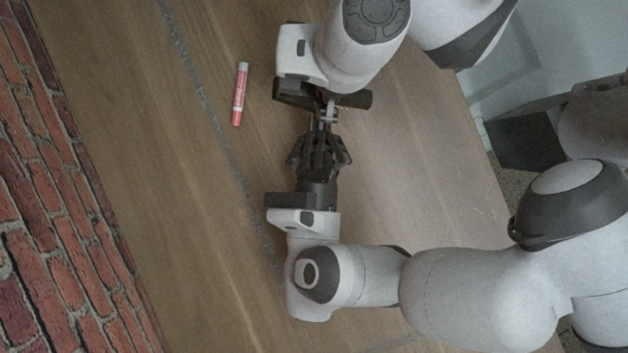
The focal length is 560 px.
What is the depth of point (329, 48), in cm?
60.9
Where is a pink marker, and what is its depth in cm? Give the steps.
Location: (241, 69)
Edges: (237, 111), (243, 62)
Apparent size = √((243 - 237)² + (111 - 62)²) = 49 px
Actual size ≈ 9.4 cm
Depth = focal length · actual size / apparent size = 560 · 9.4 / 49 = 107.4 cm
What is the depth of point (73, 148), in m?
1.087
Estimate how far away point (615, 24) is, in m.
1.522
